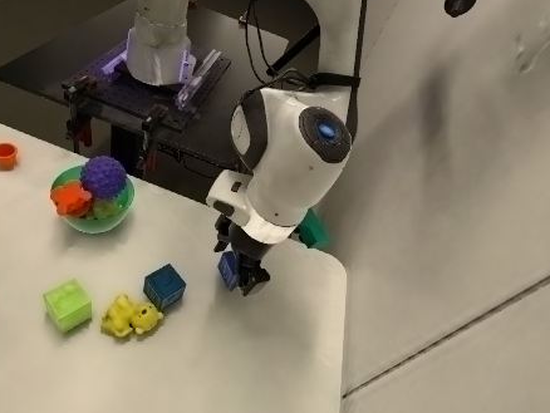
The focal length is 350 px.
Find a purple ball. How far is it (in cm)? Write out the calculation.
Pixel: (112, 182)
Edges: (80, 178), (126, 178)
Apparent size = 126 - 80 = 46 px
True size ≈ 8.1 cm
Depth = focal length * true size / apparent size = 350 * 8.1 / 46 = 61.6 cm
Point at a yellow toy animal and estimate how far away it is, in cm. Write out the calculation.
Pixel: (123, 315)
Edges: (108, 307), (151, 327)
Apparent size = sqrt((151 - 108)^2 + (327 - 307)^2) = 47 px
True size ≈ 8.1 cm
Depth = focal length * true size / apparent size = 350 * 8.1 / 47 = 60.3 cm
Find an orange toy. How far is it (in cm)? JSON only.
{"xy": [74, 196], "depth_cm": 63.2}
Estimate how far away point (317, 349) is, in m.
0.674
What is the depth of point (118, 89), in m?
0.868
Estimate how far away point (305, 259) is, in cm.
81.7
